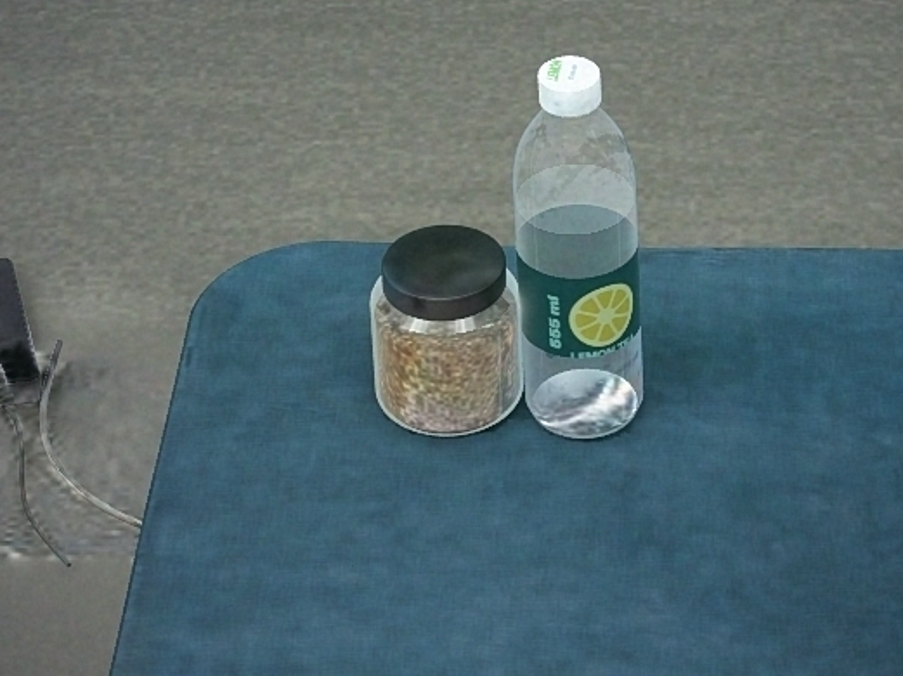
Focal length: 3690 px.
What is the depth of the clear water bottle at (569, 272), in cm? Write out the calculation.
Actual span ≈ 6.2 cm
Endpoints: (518, 275), (639, 270)
Span in the image = sqrt((639 - 518)^2 + (275 - 270)^2) = 121 px
Depth = focal length * actual span / span in the image = 3690 * 6.2 / 121 = 189.1 cm
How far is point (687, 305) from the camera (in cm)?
204.5
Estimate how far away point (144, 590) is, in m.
1.873
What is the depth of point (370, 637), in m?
1.840
